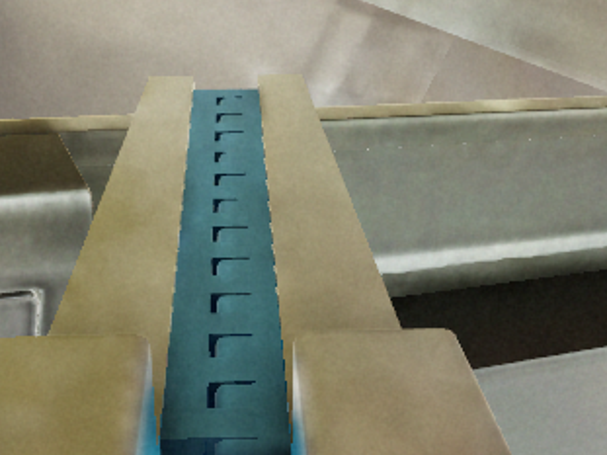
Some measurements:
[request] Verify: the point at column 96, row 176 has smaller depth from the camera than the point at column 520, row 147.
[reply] Yes.
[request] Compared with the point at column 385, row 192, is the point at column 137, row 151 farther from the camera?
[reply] No.
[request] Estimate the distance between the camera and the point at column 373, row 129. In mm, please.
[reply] 181 mm.
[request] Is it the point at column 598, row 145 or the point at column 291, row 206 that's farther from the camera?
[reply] The point at column 598, row 145.
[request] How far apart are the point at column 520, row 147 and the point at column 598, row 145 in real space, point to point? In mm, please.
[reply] 20 mm.
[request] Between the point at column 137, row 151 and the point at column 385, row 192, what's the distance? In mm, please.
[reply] 125 mm.
